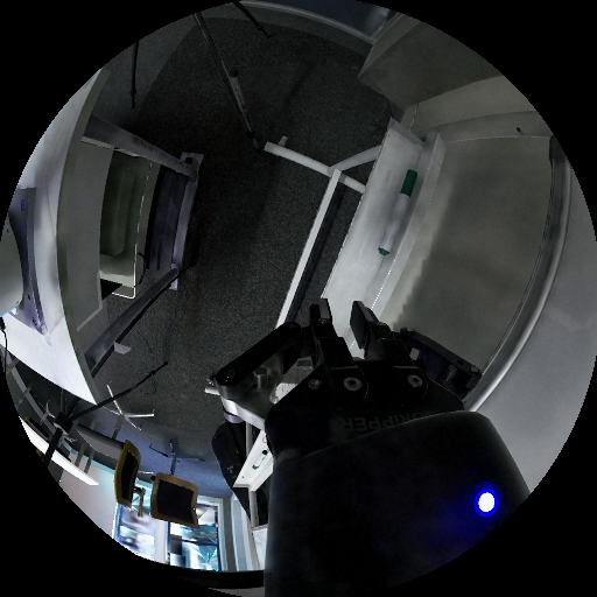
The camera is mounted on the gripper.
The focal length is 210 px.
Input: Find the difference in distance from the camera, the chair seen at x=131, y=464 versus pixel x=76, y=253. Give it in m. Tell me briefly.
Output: Something like 0.488 m.
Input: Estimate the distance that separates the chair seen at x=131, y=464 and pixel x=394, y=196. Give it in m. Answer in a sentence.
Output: The distance is about 1.907 m.
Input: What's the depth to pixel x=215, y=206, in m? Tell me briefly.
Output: Maybe 0.788 m.
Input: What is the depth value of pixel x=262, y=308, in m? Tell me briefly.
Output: 1.029 m.
